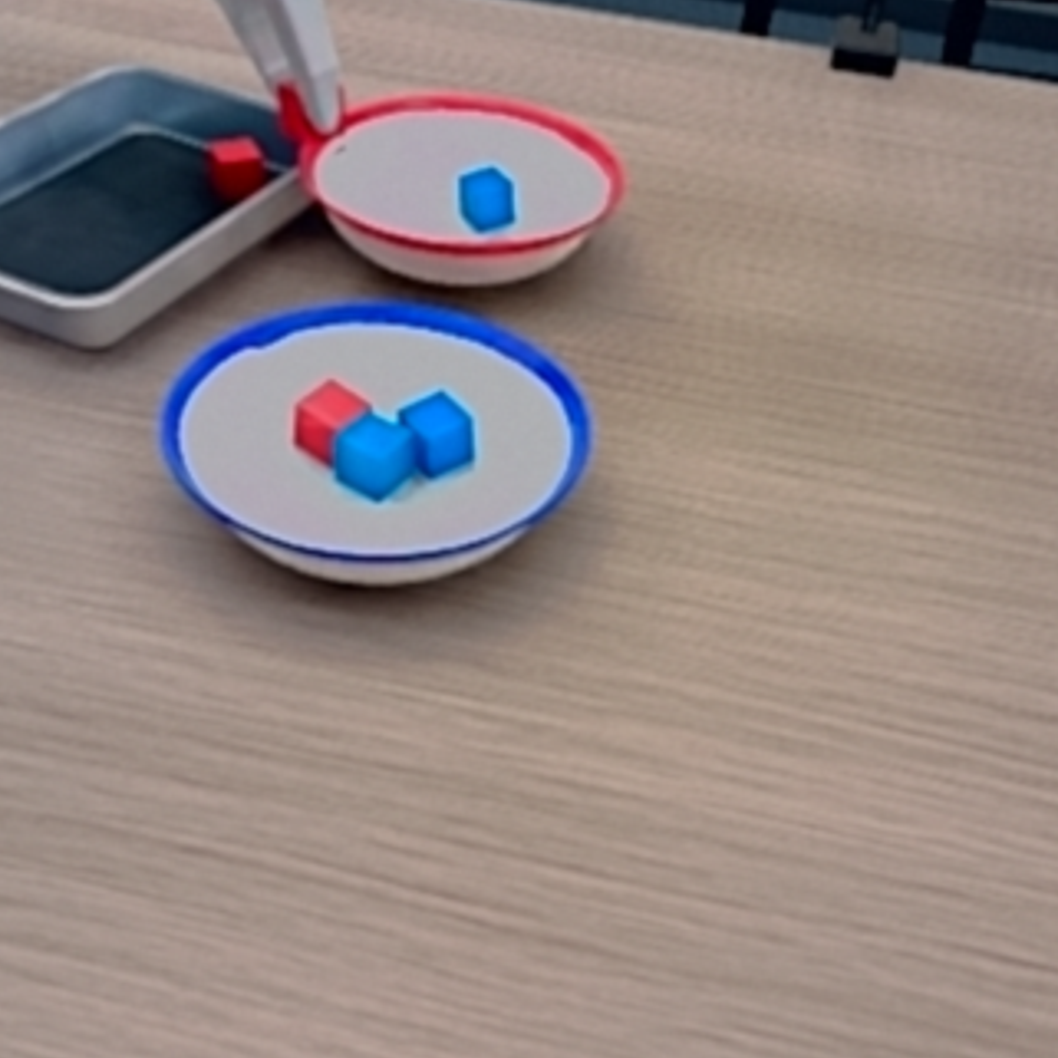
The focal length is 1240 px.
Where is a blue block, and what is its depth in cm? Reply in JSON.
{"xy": [370, 466], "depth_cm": 41.4}
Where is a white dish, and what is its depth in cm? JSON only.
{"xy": [262, 370], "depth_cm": 44.2}
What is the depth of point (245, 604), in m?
0.40
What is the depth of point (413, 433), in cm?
42.1
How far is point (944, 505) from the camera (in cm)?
45.9
